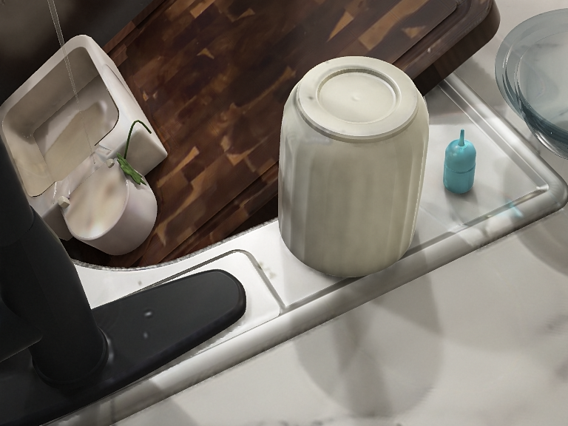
| distance from camera to the small teal-blue bottle seen at (452, 177) | 25.3 inches |
| the point at (461, 194)/the green herb sprig seen at (135, 174) closer to camera | The point at (461, 194) |
| more distant: the point at (71, 425) or the point at (106, 254) | The point at (106, 254) |
| estimated depth of the point at (205, 219) | 29.4 inches |
| real distance the green herb sprig seen at (135, 174) to the point at (427, 87) | 11.1 inches |
